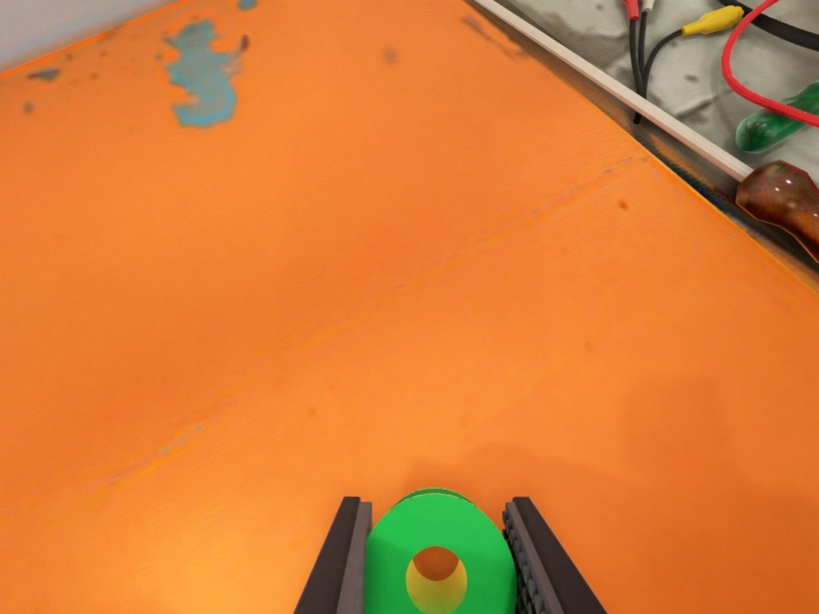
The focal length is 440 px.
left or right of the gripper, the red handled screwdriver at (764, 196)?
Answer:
right
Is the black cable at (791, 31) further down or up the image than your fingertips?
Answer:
up
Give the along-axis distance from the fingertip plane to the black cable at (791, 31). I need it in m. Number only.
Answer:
0.124
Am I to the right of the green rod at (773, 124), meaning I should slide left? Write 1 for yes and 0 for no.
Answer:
0
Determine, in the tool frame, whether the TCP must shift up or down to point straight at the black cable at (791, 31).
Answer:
up
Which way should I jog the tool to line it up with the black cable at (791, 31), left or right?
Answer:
right
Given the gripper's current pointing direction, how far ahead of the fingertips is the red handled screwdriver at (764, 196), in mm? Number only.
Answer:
74
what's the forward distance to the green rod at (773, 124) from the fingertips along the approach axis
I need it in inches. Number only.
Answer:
3.4
